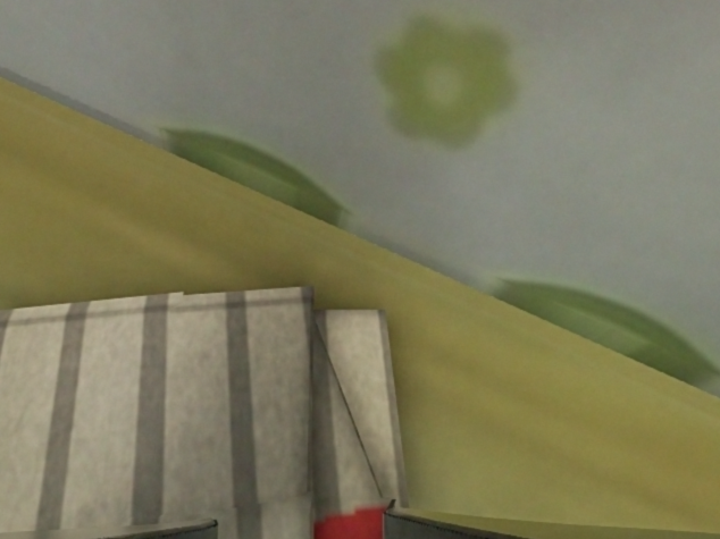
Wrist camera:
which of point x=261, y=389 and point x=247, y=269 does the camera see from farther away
Point x=247, y=269 is further.

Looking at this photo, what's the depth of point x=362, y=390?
Roughly 17 centimetres from the viewpoint.

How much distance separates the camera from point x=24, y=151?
The depth is 21 centimetres.

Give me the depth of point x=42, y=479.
Approximately 14 centimetres.

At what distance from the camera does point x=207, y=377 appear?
About 16 centimetres from the camera.

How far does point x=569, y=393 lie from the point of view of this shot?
20 centimetres, roughly.

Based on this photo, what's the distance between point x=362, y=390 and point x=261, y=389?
About 3 centimetres, straight-line.

